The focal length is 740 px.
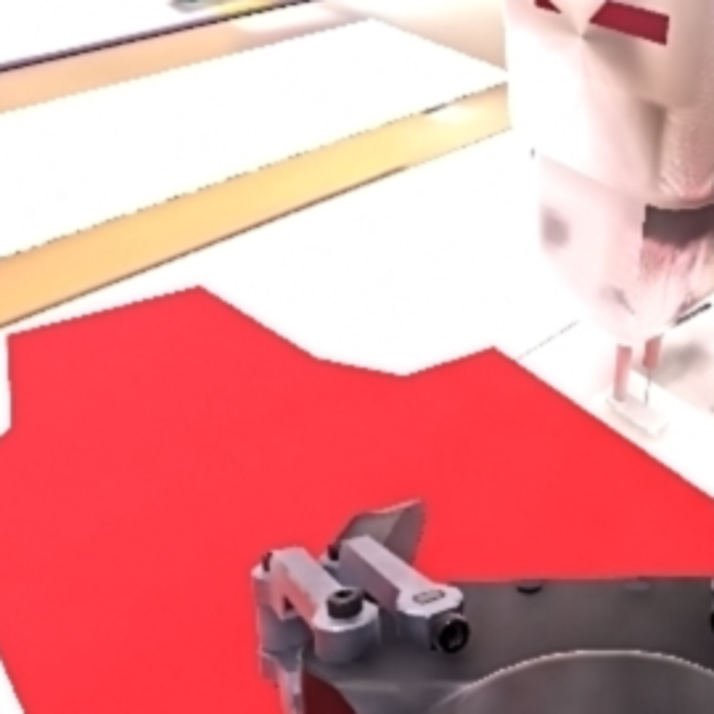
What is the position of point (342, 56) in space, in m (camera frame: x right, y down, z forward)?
(-0.003, -0.276, 0.707)

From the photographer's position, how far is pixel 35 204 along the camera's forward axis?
54.2cm

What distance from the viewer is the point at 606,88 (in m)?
0.185

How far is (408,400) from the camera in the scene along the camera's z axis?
0.342m

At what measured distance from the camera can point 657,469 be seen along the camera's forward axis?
0.284 meters

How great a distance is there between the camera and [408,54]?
2.286 ft

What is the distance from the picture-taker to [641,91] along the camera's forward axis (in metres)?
0.175

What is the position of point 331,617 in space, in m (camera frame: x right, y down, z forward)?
(-0.002, 0.041, 0.119)

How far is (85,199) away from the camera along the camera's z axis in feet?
1.769

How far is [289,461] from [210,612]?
0.229ft

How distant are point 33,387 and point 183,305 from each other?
0.079 metres

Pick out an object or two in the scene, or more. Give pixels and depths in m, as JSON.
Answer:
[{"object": "white sheet", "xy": [323, 88], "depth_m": 0.650}]

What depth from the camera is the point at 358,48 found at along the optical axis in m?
0.720

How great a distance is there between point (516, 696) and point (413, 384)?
0.268m
